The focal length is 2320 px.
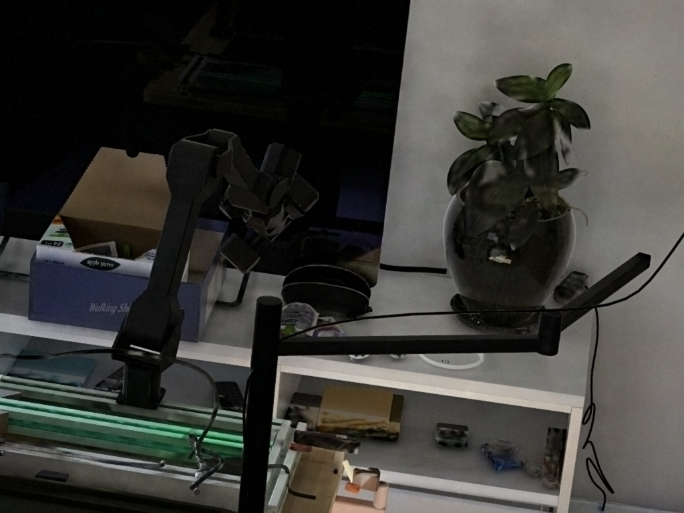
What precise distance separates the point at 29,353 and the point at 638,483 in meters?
1.246

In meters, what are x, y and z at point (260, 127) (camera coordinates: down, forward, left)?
(-0.234, 4.230, 0.148)

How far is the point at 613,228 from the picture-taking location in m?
4.473

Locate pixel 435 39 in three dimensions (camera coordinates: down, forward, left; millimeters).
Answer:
(-409, 4368, -175)

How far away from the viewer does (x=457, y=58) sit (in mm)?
4378

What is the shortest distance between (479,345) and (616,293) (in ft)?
5.759

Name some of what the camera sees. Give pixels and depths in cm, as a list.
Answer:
- potted plant [518, 200]: 405.9 cm
- tan paperback [341, 412]: 429.7 cm
- small dark block [448, 439]: 425.5 cm

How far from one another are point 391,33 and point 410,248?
545 mm

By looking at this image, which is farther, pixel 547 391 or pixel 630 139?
pixel 630 139

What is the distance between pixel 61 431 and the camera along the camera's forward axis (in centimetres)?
345.4

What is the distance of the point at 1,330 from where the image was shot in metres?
4.154

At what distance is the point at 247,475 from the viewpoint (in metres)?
2.791

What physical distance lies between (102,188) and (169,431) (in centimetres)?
84.1

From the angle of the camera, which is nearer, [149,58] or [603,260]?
[149,58]

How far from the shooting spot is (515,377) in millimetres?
4089

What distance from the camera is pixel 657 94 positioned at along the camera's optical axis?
4366 millimetres

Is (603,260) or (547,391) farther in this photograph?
(603,260)

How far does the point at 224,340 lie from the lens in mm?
4117
